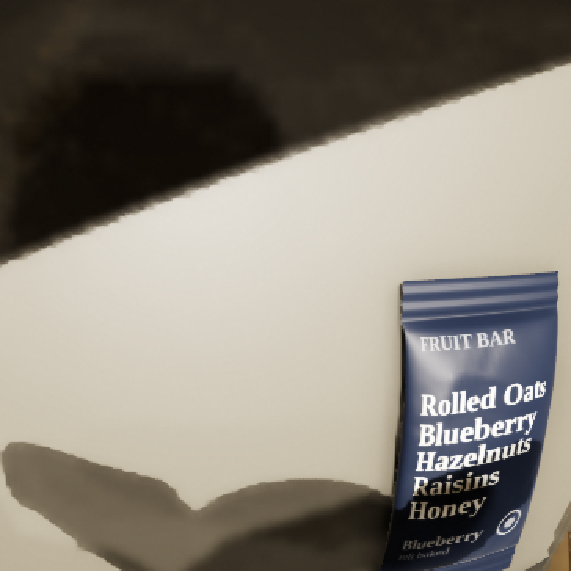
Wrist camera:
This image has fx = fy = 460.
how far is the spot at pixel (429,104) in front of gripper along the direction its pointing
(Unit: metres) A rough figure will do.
About 0.06 metres along the axis.

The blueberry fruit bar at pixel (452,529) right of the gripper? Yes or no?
yes

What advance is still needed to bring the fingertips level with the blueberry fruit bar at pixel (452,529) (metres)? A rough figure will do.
Approximately 0.01 metres.

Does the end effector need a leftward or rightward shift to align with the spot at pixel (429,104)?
I'd say right.

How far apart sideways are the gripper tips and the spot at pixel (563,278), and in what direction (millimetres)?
Looks like 113 millimetres right.

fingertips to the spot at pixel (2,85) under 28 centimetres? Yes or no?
yes

